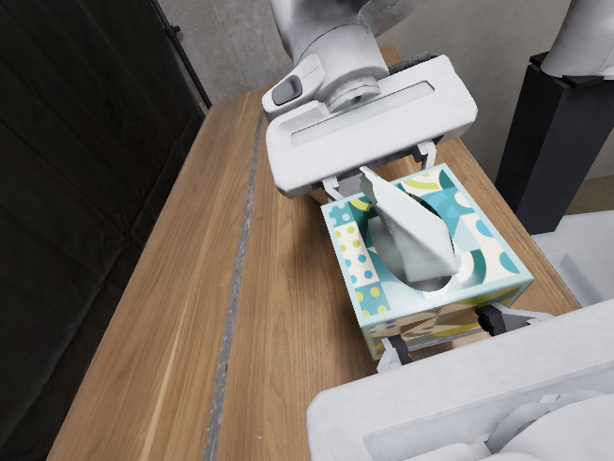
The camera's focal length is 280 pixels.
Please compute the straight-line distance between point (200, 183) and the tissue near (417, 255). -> Around 28.4 inches.
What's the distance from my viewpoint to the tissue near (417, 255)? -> 7.0 inches, roughly.
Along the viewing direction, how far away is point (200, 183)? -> Its depth is about 30.7 inches.
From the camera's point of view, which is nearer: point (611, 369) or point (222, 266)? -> It looks like point (611, 369) is nearer.
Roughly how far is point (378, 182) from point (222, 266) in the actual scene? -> The distance is about 17.5 inches.
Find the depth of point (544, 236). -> Its depth is about 37.9 inches.
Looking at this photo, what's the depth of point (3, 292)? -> Close to 15.1 inches.
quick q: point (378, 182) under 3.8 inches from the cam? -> No.
